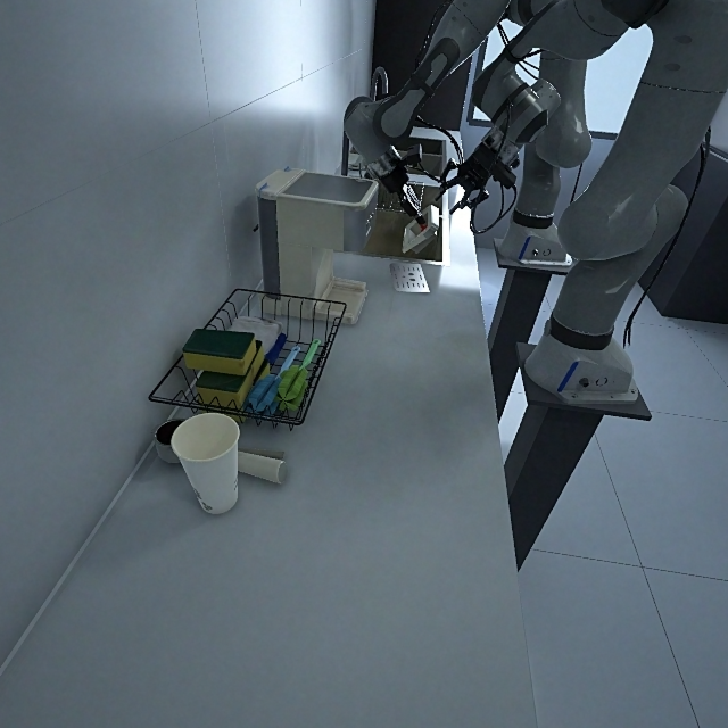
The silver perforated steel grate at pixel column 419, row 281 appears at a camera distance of 125 centimeters.
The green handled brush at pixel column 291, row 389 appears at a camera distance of 78 centimeters.
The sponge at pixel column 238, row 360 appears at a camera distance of 74 centimeters.
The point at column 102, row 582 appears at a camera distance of 57 centimeters.
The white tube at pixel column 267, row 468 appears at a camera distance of 69 centimeters.
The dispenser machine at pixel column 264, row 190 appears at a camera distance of 92 centimeters.
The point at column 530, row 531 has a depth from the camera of 123 centimeters.
